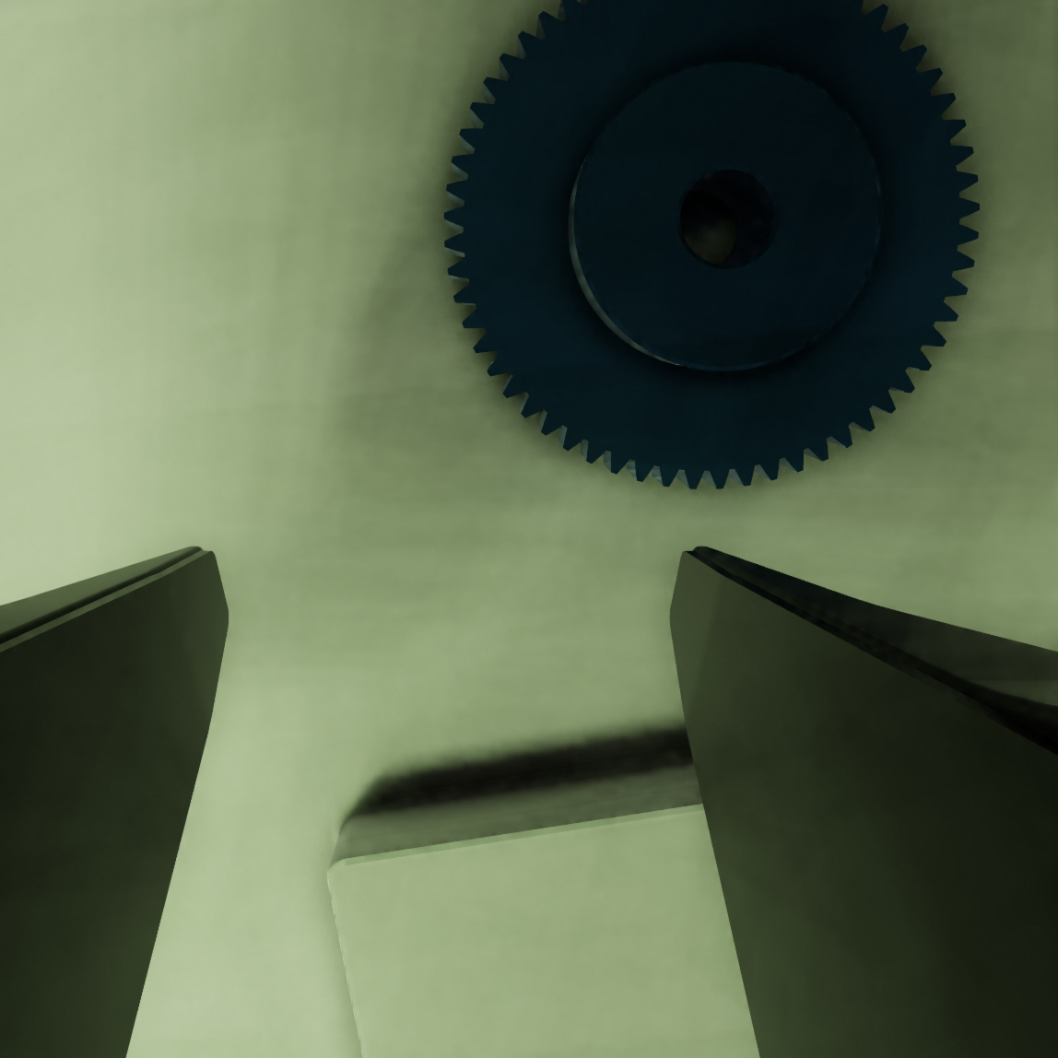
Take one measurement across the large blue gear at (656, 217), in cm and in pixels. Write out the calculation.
Real size ≈ 6.1 cm
Edges: (444, 217), (963, 217)
Size in pixels = 963 - 444 = 519 px
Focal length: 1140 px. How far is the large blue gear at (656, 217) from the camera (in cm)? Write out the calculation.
Distance from the camera = focal length × real size / size in pixels = 1140 × 6.1 / 519 = 13.4 cm
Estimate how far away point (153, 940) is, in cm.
10.0
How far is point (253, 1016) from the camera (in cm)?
16.0
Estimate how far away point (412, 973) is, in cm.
14.3
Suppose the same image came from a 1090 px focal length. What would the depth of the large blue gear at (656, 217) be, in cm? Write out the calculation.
Distance from the camera = focal length × real size / size in pixels = 1090 × 6.1 / 519 = 12.8 cm
